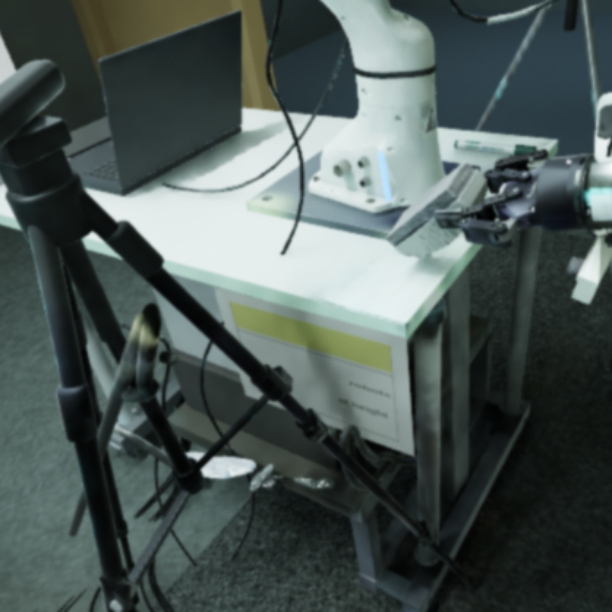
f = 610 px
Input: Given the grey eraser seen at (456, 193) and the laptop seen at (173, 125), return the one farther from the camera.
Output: The laptop is further.
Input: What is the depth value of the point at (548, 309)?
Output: It's about 1.801 metres away.
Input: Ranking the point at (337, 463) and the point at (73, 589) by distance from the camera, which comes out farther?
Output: The farther one is the point at (73, 589).
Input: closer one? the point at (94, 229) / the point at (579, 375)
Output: Should be the point at (94, 229).
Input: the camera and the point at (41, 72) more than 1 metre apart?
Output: nope
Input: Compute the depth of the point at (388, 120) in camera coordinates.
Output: I'd estimate 0.853 metres.
